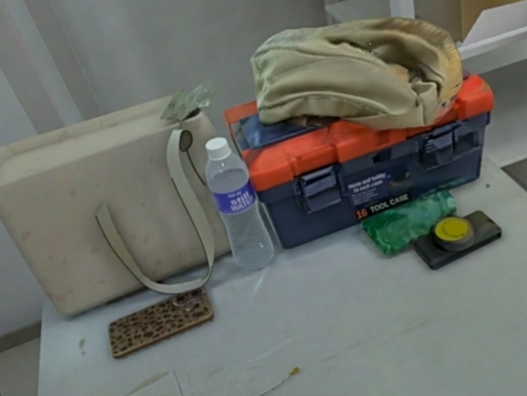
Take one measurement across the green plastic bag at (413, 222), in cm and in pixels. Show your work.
True span ~ 14.8 cm
Endpoints: (370, 238), (456, 207)
Apparent span = sqrt((456 - 370)**2 + (238 - 207)**2) = 91 px
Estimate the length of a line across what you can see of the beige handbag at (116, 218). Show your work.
True span ~ 27.0 cm
Endpoints: (86, 120), (138, 288)
Apparent span = sqrt((138 - 86)**2 + (288 - 120)**2) = 176 px
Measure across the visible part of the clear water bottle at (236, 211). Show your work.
True span ~ 5.7 cm
Endpoints: (221, 217), (257, 205)
Apparent span = sqrt((257 - 221)**2 + (217 - 205)**2) = 38 px
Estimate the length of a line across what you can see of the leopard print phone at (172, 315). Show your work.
True span ~ 15.2 cm
Endpoints: (109, 342), (209, 300)
Apparent span = sqrt((209 - 109)**2 + (342 - 300)**2) = 108 px
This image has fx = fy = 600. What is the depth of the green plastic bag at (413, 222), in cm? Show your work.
Depth = focal length * true span / apparent span = 600 * 14.8 / 91 = 97.6 cm
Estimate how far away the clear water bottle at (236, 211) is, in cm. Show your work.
Depth = focal length * true span / apparent span = 600 * 5.7 / 38 = 90.0 cm
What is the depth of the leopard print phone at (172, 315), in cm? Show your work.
Depth = focal length * true span / apparent span = 600 * 15.2 / 108 = 84.4 cm
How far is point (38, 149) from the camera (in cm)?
88.8
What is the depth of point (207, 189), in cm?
90.9
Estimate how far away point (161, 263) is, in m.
0.935
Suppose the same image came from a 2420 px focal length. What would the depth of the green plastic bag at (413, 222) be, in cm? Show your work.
Depth = focal length * true span / apparent span = 2420 * 14.8 / 91 = 393.6 cm
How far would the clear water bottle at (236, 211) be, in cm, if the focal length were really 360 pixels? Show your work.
Depth = focal length * true span / apparent span = 360 * 5.7 / 38 = 54.0 cm
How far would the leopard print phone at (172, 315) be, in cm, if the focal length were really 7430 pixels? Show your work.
Depth = focal length * true span / apparent span = 7430 * 15.2 / 108 = 1045.7 cm
